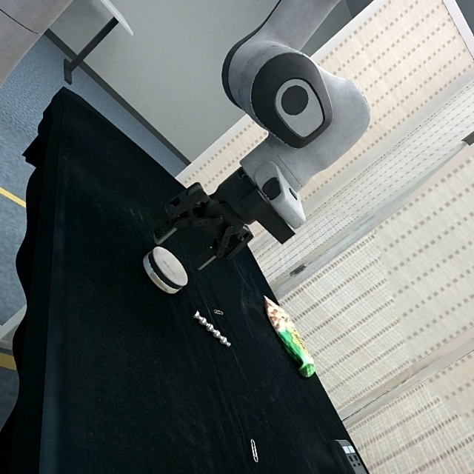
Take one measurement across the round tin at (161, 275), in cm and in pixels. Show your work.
Physical span ≈ 7.1 cm
Edges: (145, 256), (175, 292)
Apparent span = √((175 − 145)² + (292 − 256)²) = 47 px
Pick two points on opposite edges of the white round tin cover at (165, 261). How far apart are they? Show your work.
Physical span ≈ 7.3 cm
Edges: (154, 247), (185, 285)
Apparent span = √((185 − 154)² + (285 − 247)²) = 49 px
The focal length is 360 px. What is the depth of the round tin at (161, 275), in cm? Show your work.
Distance from the camera = focal length × physical span ÷ apparent span = 360 × 7.1 ÷ 47 = 54.4 cm
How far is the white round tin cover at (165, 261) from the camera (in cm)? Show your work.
Distance from the camera = focal length × physical span ÷ apparent span = 360 × 7.3 ÷ 49 = 53.6 cm
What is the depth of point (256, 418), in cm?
49.9
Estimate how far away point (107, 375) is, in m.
0.327
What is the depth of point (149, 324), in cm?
43.7
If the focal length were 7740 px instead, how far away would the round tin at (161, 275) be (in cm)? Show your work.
Distance from the camera = focal length × physical span ÷ apparent span = 7740 × 7.1 ÷ 47 = 1169.2 cm
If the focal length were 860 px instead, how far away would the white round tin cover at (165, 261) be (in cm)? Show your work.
Distance from the camera = focal length × physical span ÷ apparent span = 860 × 7.3 ÷ 49 = 128.1 cm
